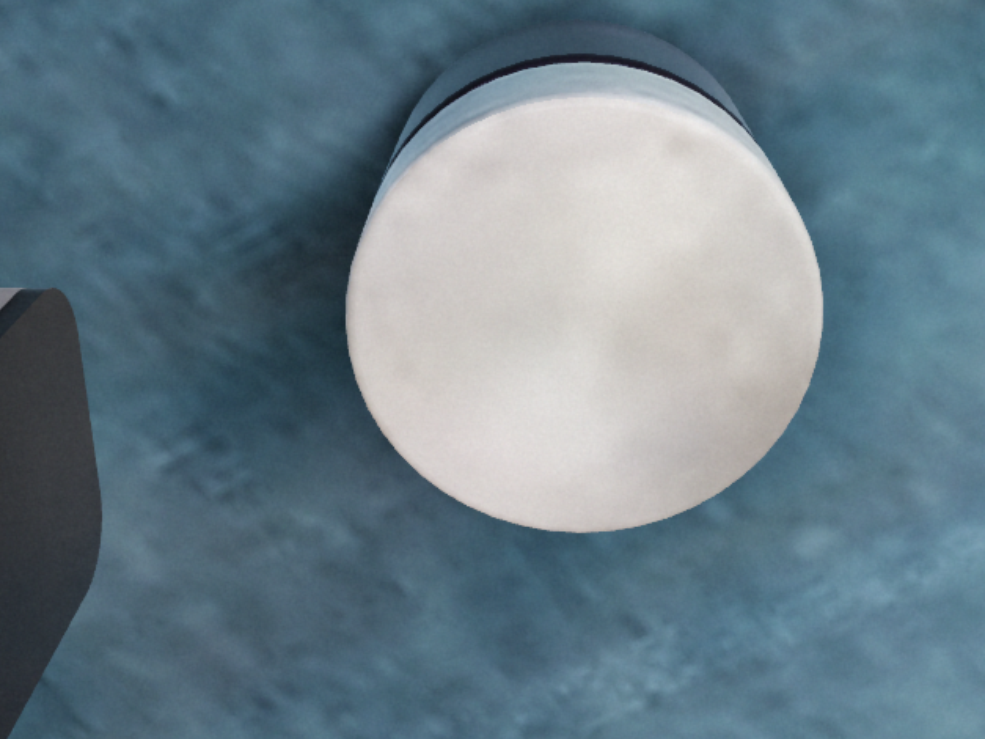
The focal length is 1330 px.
Q1. fingers -> the surface at (200, 151): lateral, vertical, depth? Answer in a sentence.
A1. The displacement from the fingertips to the surface at (200, 151) in the end-effector frame is 4.0cm left, 0.2cm up and 5.6cm forward.

